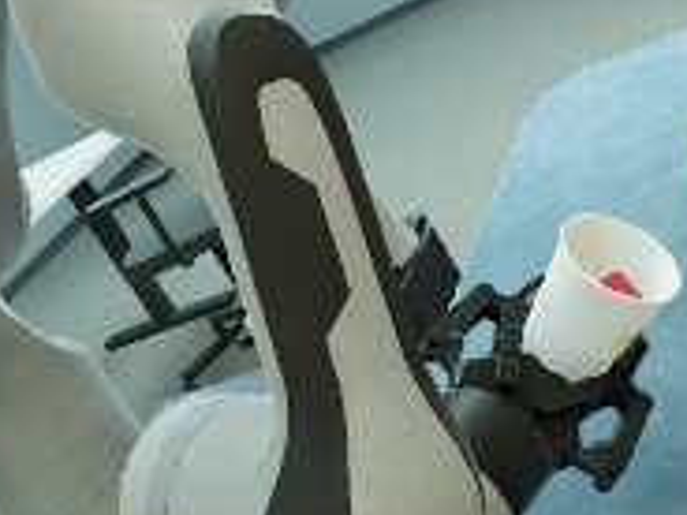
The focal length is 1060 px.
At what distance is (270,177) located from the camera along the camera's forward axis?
0.399 m

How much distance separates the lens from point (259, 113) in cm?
40.3

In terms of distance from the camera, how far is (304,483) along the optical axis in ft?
1.266

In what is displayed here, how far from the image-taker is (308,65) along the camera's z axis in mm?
425

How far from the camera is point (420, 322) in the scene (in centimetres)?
115.1

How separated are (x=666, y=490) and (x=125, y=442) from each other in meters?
0.358

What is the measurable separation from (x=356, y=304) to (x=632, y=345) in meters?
0.293

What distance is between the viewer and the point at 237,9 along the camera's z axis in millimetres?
421

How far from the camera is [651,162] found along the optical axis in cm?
107.5

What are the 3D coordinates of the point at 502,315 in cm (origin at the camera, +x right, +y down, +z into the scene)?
(9.7, 3.5, 65.2)

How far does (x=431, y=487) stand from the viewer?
1.306 ft

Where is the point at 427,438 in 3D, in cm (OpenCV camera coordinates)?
(3.2, 6.8, 40.7)

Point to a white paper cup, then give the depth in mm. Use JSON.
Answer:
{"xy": [580, 334], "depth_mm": 605}
